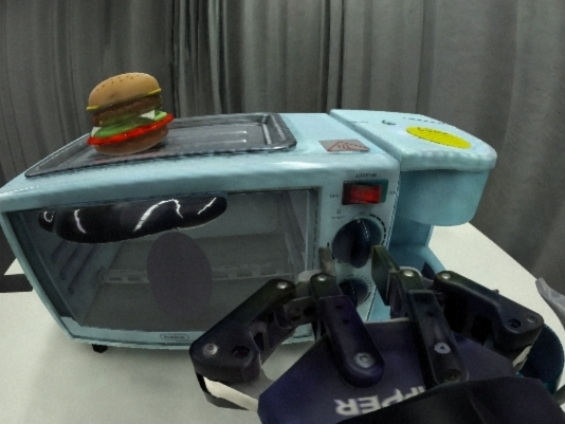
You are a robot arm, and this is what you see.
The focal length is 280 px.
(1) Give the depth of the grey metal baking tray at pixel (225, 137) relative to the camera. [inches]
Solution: 9.3 inches
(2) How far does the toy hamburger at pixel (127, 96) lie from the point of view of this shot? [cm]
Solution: 17.7 centimetres
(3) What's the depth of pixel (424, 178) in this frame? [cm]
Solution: 19.2 centimetres
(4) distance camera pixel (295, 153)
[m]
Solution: 0.172 metres
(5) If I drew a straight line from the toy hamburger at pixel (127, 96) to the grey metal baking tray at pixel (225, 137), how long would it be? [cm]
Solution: 9.4 centimetres
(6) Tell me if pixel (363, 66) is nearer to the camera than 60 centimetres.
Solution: No
